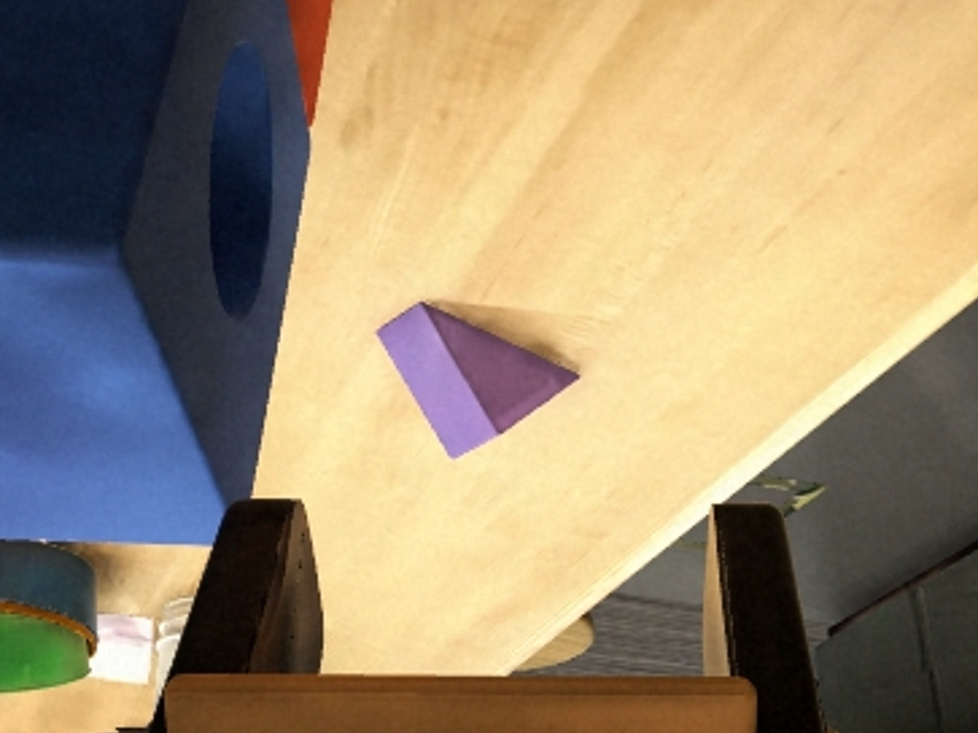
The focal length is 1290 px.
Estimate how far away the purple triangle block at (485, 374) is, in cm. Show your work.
True size ≈ 6.6 cm
Edge pixels: (443, 310), (517, 422)
Apparent size = √((517 − 443)² + (422 − 310)²) = 134 px
Depth = focal length × true size ÷ apparent size = 1290 × 6.6 ÷ 134 = 63.5 cm
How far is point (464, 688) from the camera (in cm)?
8.0
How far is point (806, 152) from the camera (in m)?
0.527
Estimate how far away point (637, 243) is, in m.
0.580
